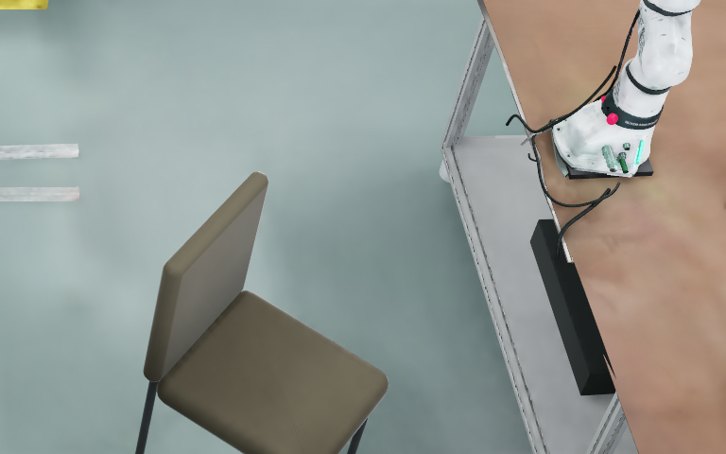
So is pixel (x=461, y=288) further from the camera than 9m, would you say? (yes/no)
No.
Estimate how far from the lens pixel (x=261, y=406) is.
Approx. 4.31m.
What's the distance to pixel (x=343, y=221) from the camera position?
Approx. 5.27m.
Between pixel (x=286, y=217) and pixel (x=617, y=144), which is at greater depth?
Pixel (x=286, y=217).
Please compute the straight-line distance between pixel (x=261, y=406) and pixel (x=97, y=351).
Approx. 0.69m.
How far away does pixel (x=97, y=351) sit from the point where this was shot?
Approx. 4.86m.
